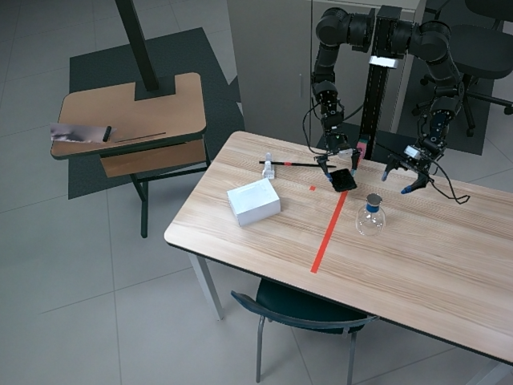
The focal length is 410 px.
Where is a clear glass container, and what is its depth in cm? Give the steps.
Location: (373, 223)
Endpoints: (355, 219), (385, 224)
Span in pixels = sqrt((385 - 355)^2 + (224 - 219)^2) = 30 px
True span ≈ 9.3 cm
Depth = focal length * true span / span in pixels = 410 * 9.3 / 30 = 127.1 cm
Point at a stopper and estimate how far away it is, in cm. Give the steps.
Location: (374, 207)
Endpoints: (373, 213), (374, 193)
Span in pixels = sqrt((374 - 373)^2 + (213 - 193)^2) = 20 px
True span ≈ 6.3 cm
Depth = focal length * true span / span in pixels = 410 * 6.3 / 20 = 129.2 cm
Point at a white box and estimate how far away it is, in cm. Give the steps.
Location: (255, 200)
Endpoints: (232, 209), (276, 193)
Span in pixels = sqrt((276 - 232)^2 + (209 - 193)^2) = 47 px
True span ≈ 16.0 cm
Depth = focal length * true span / span in pixels = 410 * 16.0 / 47 = 139.6 cm
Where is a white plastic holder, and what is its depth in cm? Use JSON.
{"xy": [269, 167], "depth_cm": 154.3}
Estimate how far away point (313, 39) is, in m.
1.974
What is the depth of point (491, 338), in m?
1.103
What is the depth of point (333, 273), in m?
1.270
